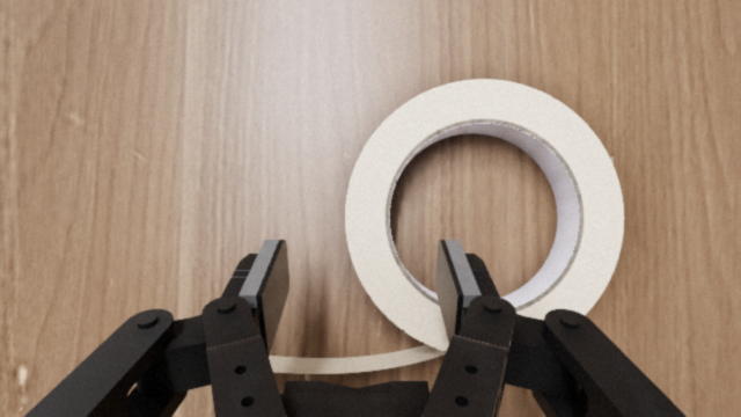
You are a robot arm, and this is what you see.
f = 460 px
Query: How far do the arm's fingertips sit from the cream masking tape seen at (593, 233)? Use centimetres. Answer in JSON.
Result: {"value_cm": 10.0}
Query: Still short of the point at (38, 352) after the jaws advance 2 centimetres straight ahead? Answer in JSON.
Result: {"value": true}
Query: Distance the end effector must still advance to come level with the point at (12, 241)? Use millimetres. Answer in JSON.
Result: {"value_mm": 53}
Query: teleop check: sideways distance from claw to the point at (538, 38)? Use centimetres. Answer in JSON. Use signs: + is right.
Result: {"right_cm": 8.2}
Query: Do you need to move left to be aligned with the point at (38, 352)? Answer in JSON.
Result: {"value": true}
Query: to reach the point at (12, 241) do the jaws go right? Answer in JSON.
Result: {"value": false}
